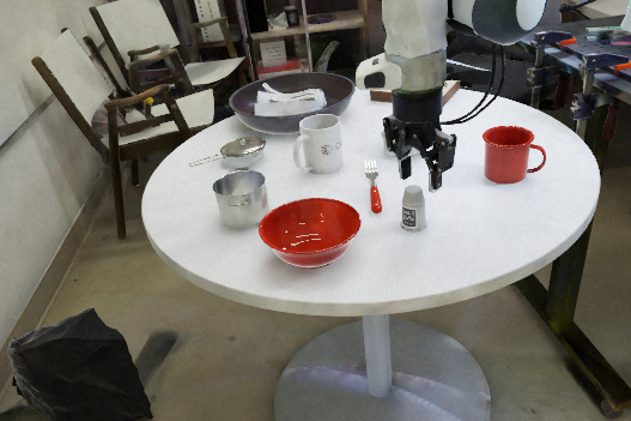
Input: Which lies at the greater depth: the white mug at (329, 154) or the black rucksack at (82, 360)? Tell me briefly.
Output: Looks like the black rucksack.
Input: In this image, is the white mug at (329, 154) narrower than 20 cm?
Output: yes
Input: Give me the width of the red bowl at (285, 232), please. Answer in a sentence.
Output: I'd estimate 15 cm.
